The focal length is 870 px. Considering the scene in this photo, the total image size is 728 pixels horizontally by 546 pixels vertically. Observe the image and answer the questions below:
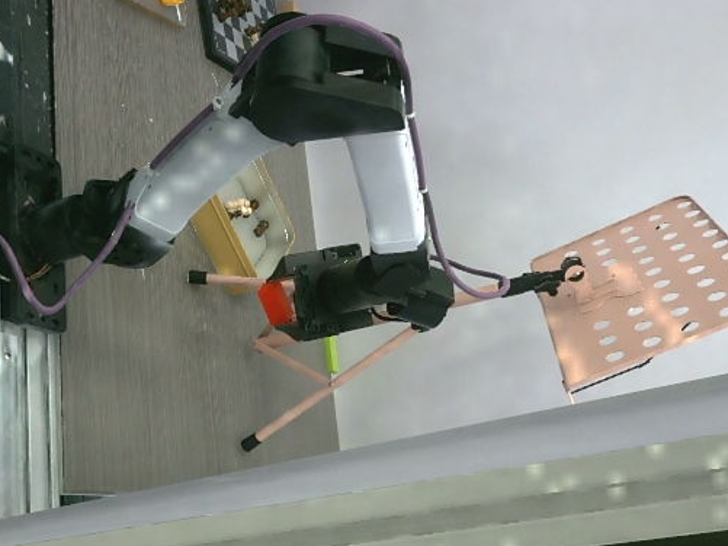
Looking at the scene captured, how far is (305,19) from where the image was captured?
2.172ft

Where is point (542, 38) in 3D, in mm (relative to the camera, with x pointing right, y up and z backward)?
(328, 430, -1616)

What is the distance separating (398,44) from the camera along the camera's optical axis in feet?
2.474

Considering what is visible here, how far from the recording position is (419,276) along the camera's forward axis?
89.7cm

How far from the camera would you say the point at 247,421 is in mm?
1265

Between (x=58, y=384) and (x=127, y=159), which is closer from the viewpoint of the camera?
(x=58, y=384)

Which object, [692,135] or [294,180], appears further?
[294,180]

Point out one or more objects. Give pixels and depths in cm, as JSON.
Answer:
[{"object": "red block", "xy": [273, 296], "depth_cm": 108.9}, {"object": "pink music stand", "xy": [618, 285], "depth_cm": 113.0}]

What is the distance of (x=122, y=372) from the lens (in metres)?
1.026

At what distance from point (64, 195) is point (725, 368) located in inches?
39.52

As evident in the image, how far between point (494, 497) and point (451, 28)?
4.659 ft

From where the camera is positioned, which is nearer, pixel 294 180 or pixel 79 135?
pixel 79 135

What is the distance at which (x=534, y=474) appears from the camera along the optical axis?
40.0cm

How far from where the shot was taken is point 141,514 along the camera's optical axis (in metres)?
0.627

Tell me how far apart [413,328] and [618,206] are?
504mm

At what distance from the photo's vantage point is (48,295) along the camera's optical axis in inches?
35.64

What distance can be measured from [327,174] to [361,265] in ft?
2.655

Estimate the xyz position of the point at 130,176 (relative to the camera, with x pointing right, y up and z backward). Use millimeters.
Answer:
(-231, 95, -867)
